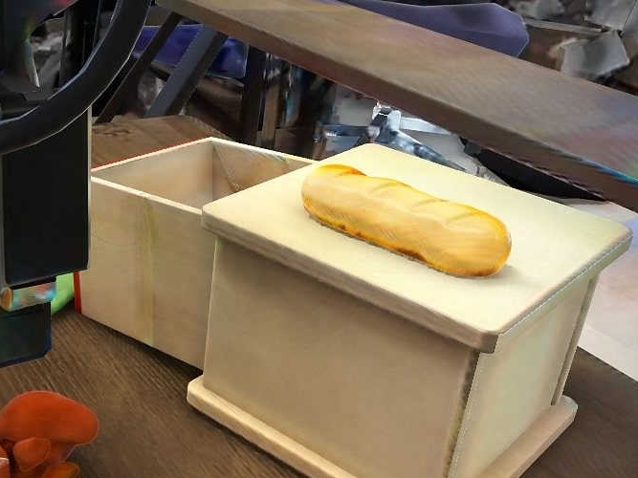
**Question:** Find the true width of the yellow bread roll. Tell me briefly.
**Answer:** 1.1 inches, roughly.

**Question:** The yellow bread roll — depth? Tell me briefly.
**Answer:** Its depth is about 15.6 inches.

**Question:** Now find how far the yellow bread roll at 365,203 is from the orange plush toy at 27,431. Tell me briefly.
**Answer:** roughly 6.9 inches

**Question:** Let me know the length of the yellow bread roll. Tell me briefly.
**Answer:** 3.8 inches, roughly.

